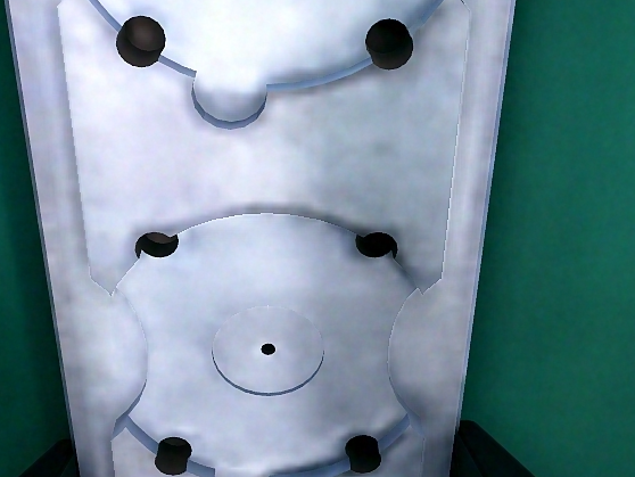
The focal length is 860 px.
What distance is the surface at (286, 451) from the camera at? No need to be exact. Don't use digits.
Ten centimetres.
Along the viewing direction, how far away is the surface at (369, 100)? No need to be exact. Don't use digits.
Eight centimetres.
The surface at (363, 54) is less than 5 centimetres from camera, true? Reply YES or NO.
NO.
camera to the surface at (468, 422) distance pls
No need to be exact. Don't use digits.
Eleven centimetres.
